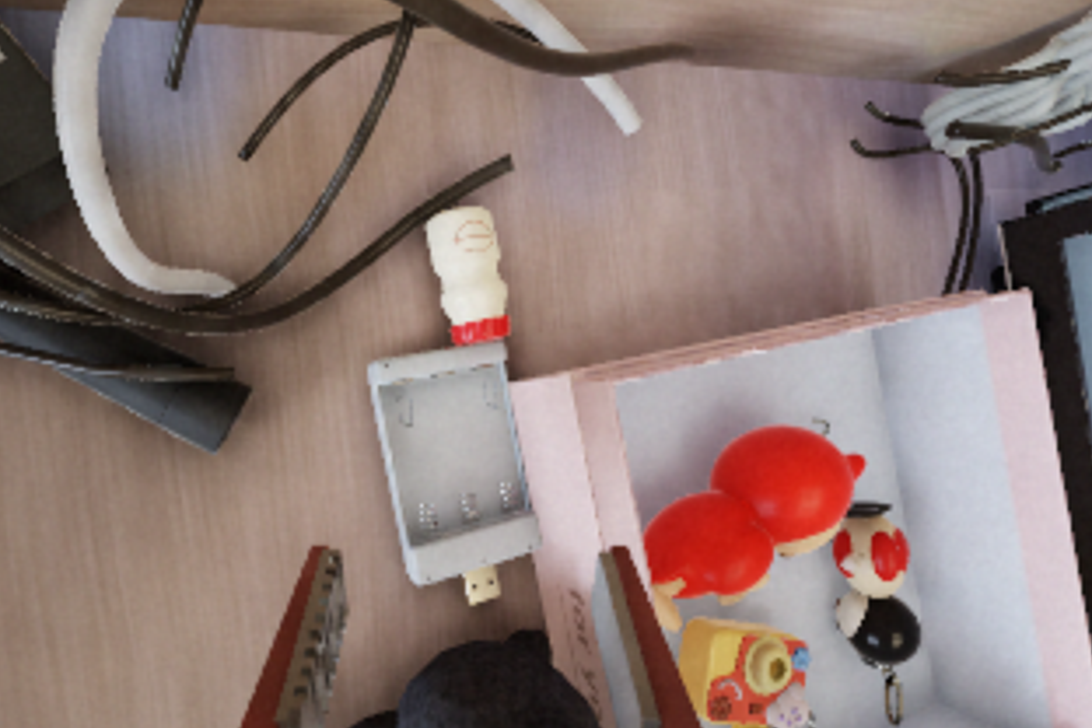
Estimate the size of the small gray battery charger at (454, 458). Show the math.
Physical size ≈ 8.9 cm
Opposite edges: (434, 350), (482, 601)
Size in the image = √((482 - 434)² + (601 - 350)²) = 256 px
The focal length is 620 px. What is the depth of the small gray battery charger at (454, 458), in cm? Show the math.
Distance = focal length × physical size / size in the image = 620 × 8.9 / 256 = 21.6 cm
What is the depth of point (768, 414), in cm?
26.9
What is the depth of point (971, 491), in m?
0.265
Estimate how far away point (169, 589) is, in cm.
19.0
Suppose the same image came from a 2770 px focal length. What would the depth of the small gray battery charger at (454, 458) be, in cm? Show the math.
Distance = focal length × physical size / size in the image = 2770 × 8.9 / 256 = 96.3 cm
